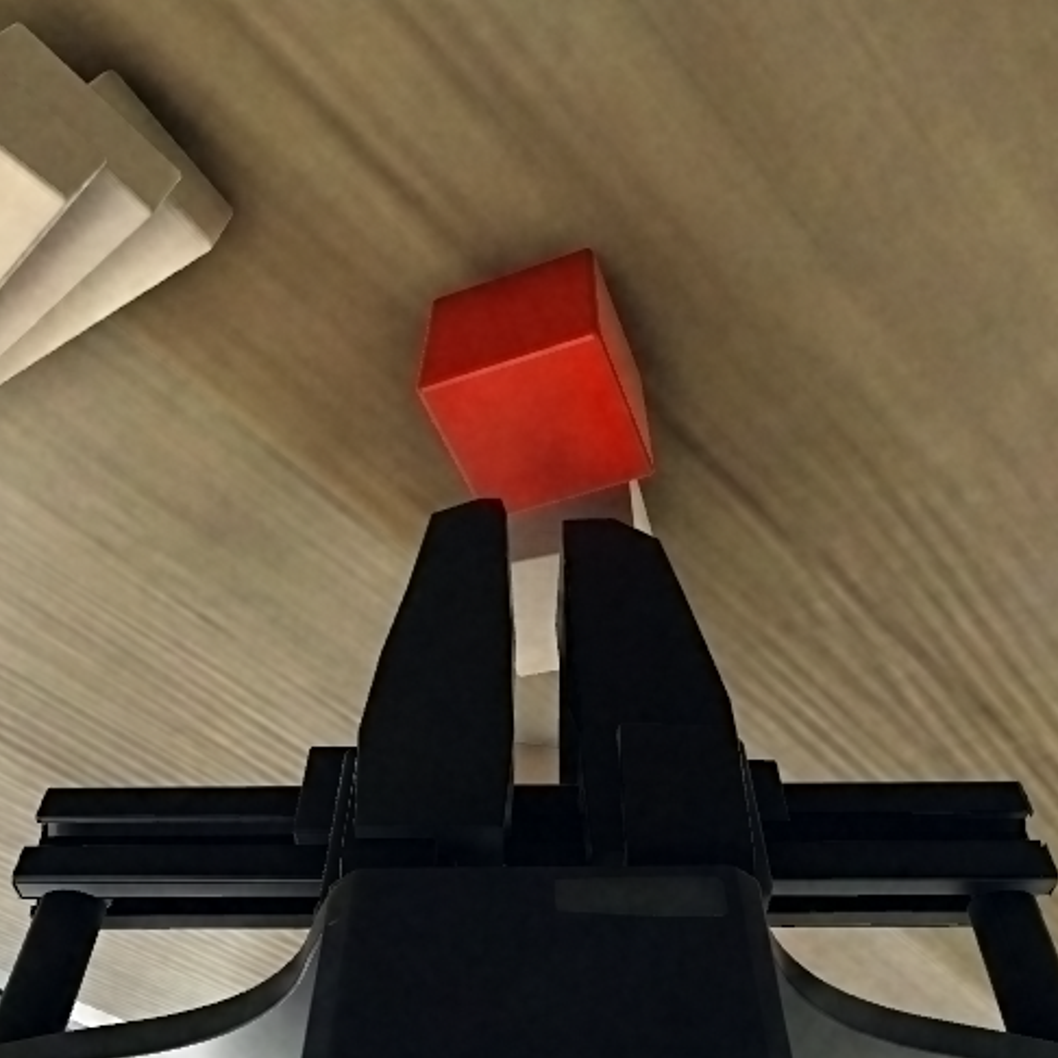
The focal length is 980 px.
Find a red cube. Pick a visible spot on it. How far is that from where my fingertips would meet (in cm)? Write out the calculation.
Where the fingertips would meet: at (535, 559), depth: about 13.5 cm
Red cube: at (545, 388), depth: about 14.6 cm
Forward = object depth - fingertip depth = 14.6 - 13.5 = 1.1 cm
Right of the fingertips: about 0.1 cm
Down from the fingertips: about -2.4 cm
Distance = sqrt(forward^2 + right^2 + down^2) = sqrt(1.1^2 + 0.1^2 + (-2.4)^2) = 2.6 cm
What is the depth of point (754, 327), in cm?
17.2
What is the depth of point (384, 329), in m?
0.173
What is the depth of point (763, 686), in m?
0.228
